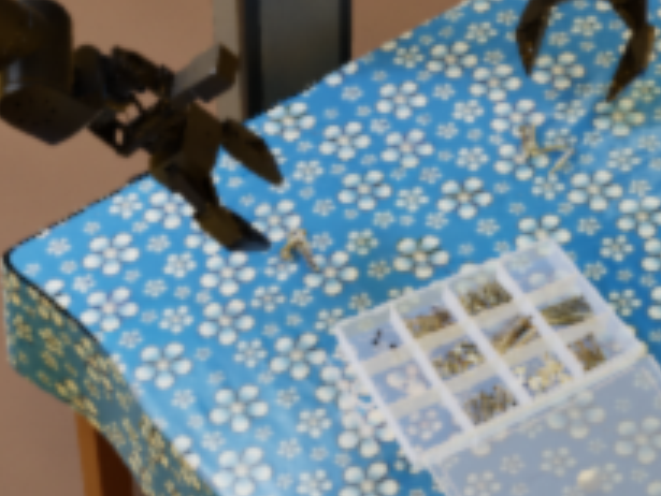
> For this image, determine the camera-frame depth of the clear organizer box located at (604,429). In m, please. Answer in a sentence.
The z-distance from the camera to the clear organizer box located at (604,429) is 2.60m.
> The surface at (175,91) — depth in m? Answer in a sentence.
The distance from the camera to the surface at (175,91) comes out to 2.59m.
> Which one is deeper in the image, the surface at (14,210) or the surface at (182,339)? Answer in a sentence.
Between the surface at (182,339) and the surface at (14,210), the more distant from the lens is the surface at (14,210).
